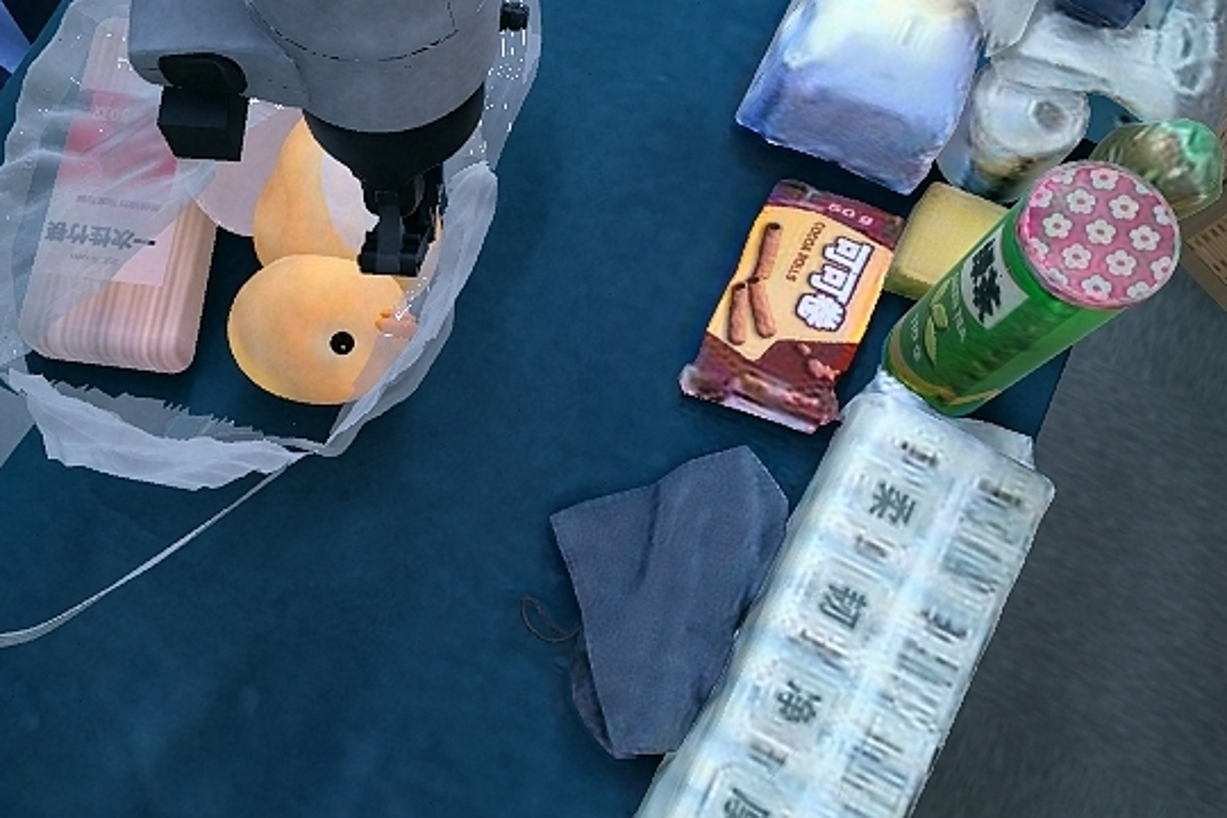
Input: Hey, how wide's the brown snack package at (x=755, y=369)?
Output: Approx. 0.087 m.
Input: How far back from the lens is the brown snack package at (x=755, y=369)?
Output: Approx. 0.709 m.
